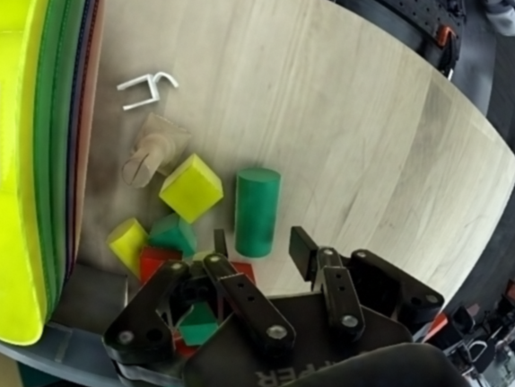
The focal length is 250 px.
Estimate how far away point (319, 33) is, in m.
0.14
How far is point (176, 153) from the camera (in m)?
0.16
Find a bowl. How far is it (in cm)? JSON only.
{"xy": [61, 114], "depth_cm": 6.1}
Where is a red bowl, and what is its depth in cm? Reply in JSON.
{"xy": [91, 73], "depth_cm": 7.5}
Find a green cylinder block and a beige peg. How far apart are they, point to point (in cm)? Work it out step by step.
Green cylinder block: at (253, 211), depth ~ 16.2 cm
Beige peg: at (155, 140), depth ~ 13.9 cm
Offset across the image ~ 7.2 cm
Depth offset = 16.2 - 13.9 = 2.3 cm
Total distance = sqrt(offset across the image**2 + depth offset**2) = sqrt(7.2**2 + 2.3**2) = 7.6 cm
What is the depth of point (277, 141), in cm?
17.2
